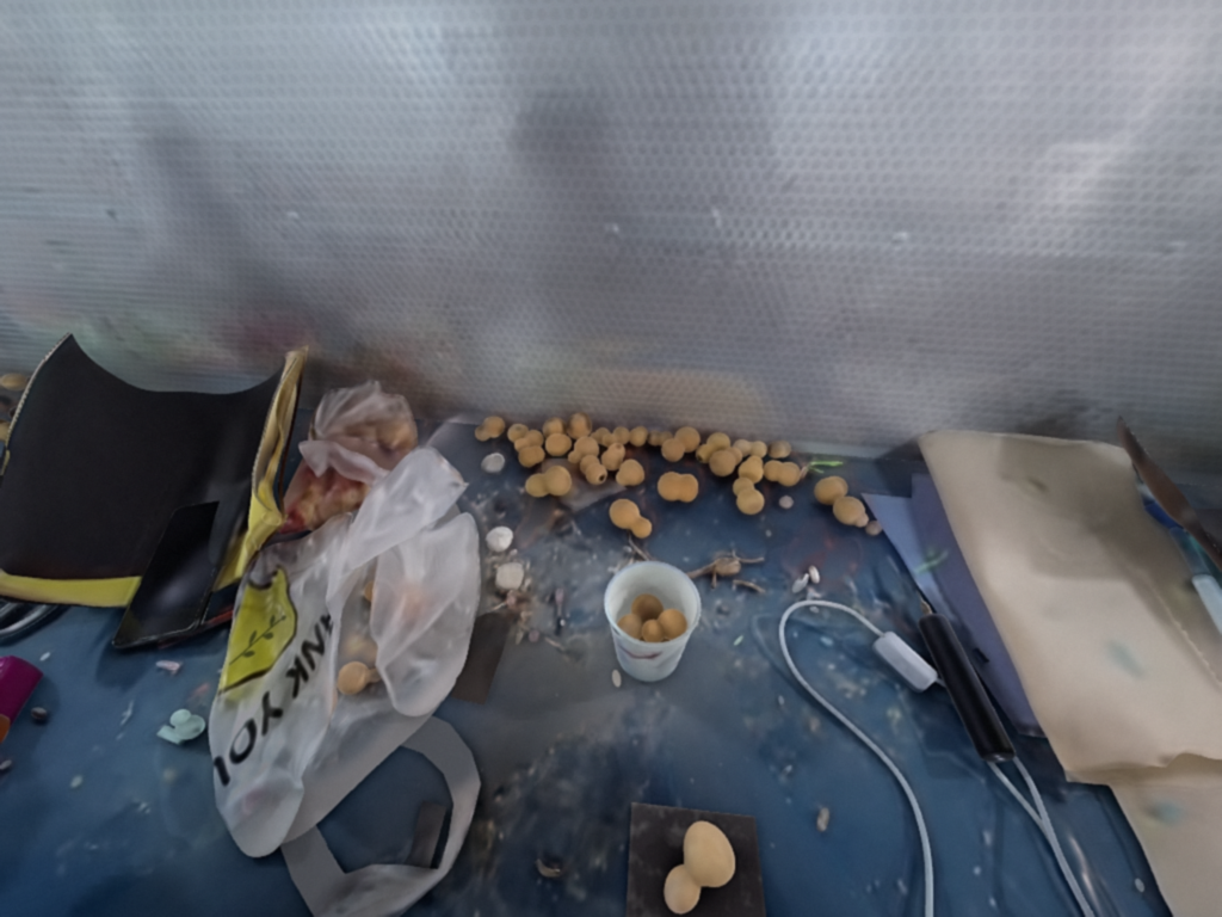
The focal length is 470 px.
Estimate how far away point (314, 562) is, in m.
0.402
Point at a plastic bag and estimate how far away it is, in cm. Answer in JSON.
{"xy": [269, 765], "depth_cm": 31.8}
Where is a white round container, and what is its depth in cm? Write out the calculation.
Position in the image: (630, 584)
Endpoints: (641, 561), (670, 673)
Apparent size = √((670 − 641)² + (673 − 561)²) = 116 px
Actual size ≈ 9.1 cm
Distance = focal length × actual size ÷ apparent size = 470 × 9.1 ÷ 116 = 36.9 cm
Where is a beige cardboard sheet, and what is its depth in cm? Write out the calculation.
Position in the image: (1074, 512)
Endpoints: (1019, 433), (1168, 765)
Apparent size = √((1168 − 1019)² + (765 − 433)²) = 364 px
Actual size ≈ 34.0 cm
Distance = focal length × actual size ÷ apparent size = 470 × 34.0 ÷ 364 = 43.9 cm
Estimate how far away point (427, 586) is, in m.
0.395
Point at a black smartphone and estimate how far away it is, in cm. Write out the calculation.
Position in the image: (173, 610)
Endpoints: (152, 642), (219, 500)
Apparent size = √((219 − 152)² + (642 − 500)²) = 157 px
Actual size ≈ 14.4 cm
Distance = focal length × actual size ÷ apparent size = 470 × 14.4 ÷ 157 = 43.1 cm
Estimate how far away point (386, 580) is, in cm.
41.7
